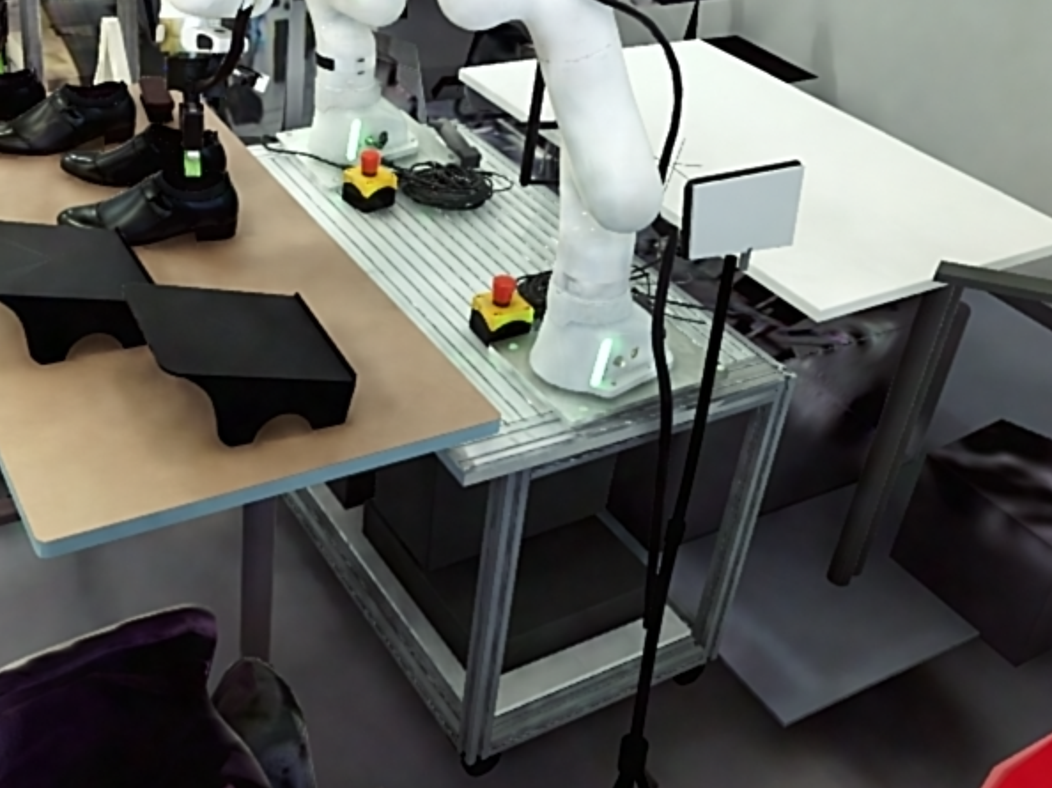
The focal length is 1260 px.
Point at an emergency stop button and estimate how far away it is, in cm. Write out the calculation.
Location: (369, 179)
Edges: (369, 150), (369, 212)
Size in pixels = 212 − 150 = 62 px
True size ≈ 11.4 cm
Depth = focal length × true size / size in pixels = 1260 × 11.4 / 62 = 231.7 cm
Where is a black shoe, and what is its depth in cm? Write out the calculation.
Location: (108, 107)
Edges: (49, 93), (60, 152)
Size in pixels = √((60 − 49)² + (152 − 93)²) = 60 px
True size ≈ 10.0 cm
Depth = focal length × true size / size in pixels = 1260 × 10.0 / 60 = 210.0 cm
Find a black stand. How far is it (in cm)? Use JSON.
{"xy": [239, 349], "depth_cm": 152.7}
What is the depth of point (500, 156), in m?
2.646
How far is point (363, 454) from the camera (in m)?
1.529
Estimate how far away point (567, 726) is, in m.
2.314
